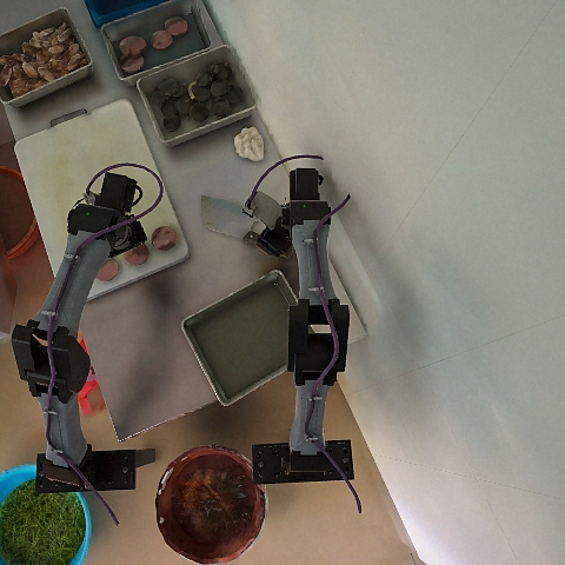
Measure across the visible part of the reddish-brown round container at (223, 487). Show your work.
Real size ~ 31.5 cm
Opposite edges: (155, 504), (268, 504)
Apparent size = 268 - 155 = 113 px
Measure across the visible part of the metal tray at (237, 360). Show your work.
Real size ~ 20.5 cm
Opposite edges: (228, 295), (273, 377)
Apparent size = sqrt((273 - 228)**2 + (377 - 295)**2) = 94 px
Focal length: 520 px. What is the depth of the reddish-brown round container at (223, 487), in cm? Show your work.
Distance from the camera = focal length * real size / apparent size = 520 * 31.5 / 113 = 145.0 cm
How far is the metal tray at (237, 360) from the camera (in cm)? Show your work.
Distance from the camera = focal length * real size / apparent size = 520 * 20.5 / 94 = 113.4 cm
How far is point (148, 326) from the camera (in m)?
1.198
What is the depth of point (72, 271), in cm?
83.1
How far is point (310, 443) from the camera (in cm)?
93.7
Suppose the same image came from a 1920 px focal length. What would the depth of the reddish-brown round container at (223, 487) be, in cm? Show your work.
Distance from the camera = focal length * real size / apparent size = 1920 * 31.5 / 113 = 535.2 cm
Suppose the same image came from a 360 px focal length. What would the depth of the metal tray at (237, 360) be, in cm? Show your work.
Distance from the camera = focal length * real size / apparent size = 360 * 20.5 / 94 = 78.5 cm
